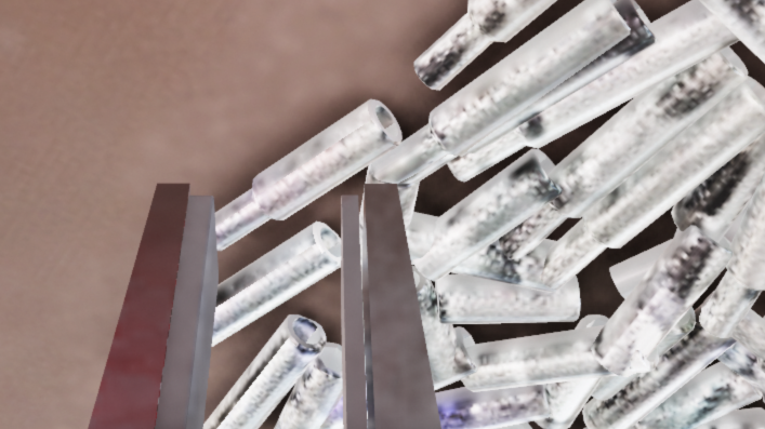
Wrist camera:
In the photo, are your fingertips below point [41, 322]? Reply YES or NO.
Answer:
NO
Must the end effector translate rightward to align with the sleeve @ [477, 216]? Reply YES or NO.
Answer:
YES
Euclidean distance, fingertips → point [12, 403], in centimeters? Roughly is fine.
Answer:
12
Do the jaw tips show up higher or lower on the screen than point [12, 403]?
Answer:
higher
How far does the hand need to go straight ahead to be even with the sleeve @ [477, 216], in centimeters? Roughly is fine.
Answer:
4
